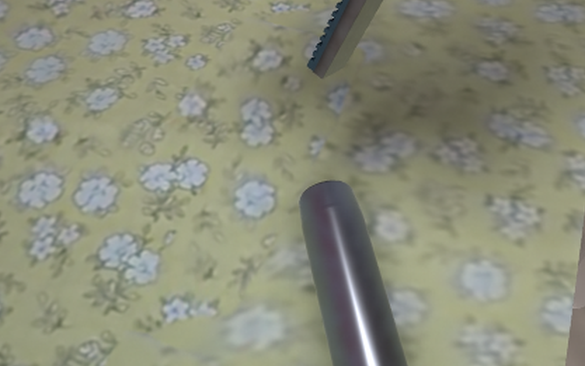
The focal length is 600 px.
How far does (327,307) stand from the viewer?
268 mm

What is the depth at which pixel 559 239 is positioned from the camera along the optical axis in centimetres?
30.9

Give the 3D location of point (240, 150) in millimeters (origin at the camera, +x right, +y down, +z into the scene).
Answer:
(-30, -19, 357)

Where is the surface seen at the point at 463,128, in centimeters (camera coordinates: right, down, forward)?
(10.4, -3.3, 35.7)

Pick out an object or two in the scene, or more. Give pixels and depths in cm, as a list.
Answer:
- silver steel pipe (340, 260): 27.4 cm

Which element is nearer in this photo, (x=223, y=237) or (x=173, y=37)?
(x=223, y=237)

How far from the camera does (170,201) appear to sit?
33.8cm

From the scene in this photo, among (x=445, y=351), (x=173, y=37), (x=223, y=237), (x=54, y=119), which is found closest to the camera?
(x=445, y=351)

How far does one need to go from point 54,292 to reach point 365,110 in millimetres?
202

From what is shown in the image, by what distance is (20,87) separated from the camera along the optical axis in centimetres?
39.7

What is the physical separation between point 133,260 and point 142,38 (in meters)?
0.172

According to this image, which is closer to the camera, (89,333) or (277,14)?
(89,333)

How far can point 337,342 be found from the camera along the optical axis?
0.257 metres

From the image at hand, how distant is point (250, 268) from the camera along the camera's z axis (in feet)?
1.019

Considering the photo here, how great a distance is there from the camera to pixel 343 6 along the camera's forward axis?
247 mm

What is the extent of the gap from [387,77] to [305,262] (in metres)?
0.144

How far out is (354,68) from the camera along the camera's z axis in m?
0.392

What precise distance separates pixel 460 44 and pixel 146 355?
0.279 m
